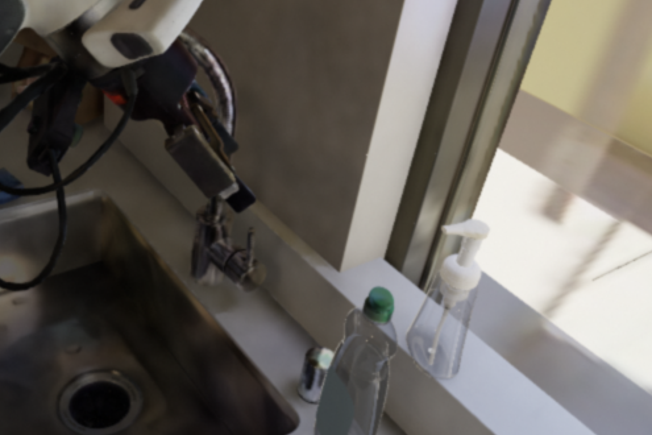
### How far is the clear bottle at (440, 310) away from the faucet at (210, 262)?
A: 36.0cm B: 19.9cm
A: 36.0cm

### Hey, how wide's the clear bottle at (440, 310)?
A: 3.2cm B: 1.7cm C: 0.9cm D: 6.1cm
D: 6.1cm

### Give me the depth of the clear bottle at (440, 310).
A: 74.9cm B: 51.4cm C: 24.2cm D: 35.2cm
A: 74.9cm

### Is it the faucet at (210, 262) or the dish soap bottle at (351, 410) that's closer to the camera?
A: the faucet B: the dish soap bottle
B: the dish soap bottle

